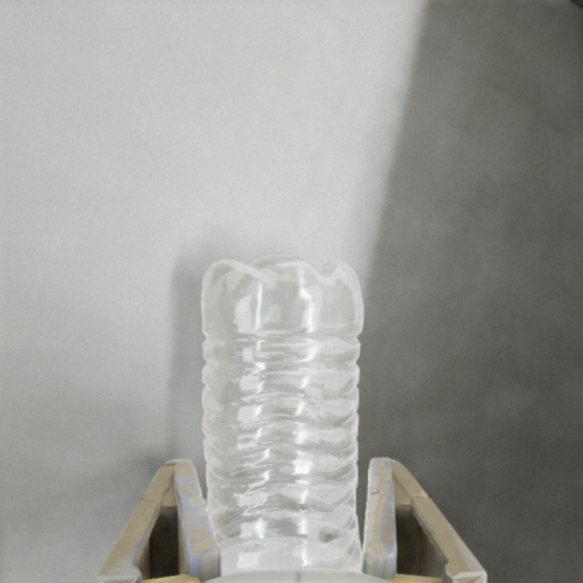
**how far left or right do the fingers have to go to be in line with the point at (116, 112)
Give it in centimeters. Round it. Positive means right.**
-7

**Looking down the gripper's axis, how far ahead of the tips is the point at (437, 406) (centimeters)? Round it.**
7

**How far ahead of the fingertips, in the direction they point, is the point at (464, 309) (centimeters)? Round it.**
8

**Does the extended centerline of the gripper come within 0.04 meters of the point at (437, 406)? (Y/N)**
N.

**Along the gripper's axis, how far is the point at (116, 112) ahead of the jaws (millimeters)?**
31

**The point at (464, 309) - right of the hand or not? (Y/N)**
Y.

